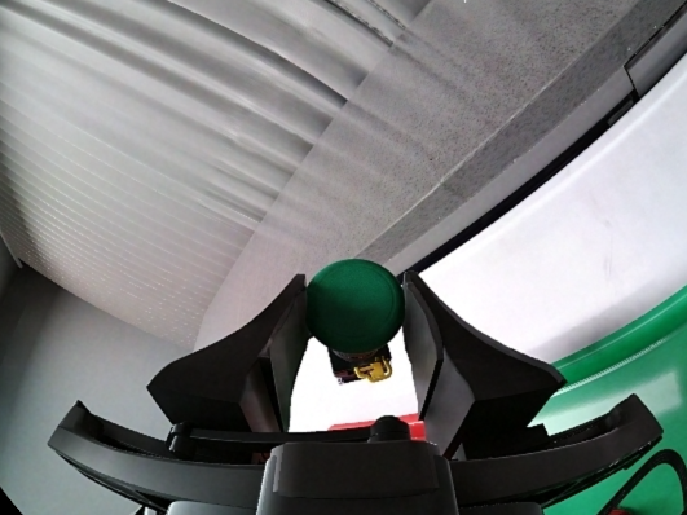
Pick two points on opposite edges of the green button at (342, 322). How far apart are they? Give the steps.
Real span ≈ 3.4 cm
Edge pixels: (305, 322), (403, 322)
Span in the image = 403 - 305 = 98 px
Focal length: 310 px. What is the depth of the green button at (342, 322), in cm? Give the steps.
Depth = focal length * real span / span in the image = 310 * 3.4 / 98 = 10.8 cm
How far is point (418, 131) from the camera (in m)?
0.38
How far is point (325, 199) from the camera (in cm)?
59.3
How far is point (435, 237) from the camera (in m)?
0.37
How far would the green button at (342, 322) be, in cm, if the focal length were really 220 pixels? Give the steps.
Depth = focal length * real span / span in the image = 220 * 3.4 / 98 = 7.6 cm
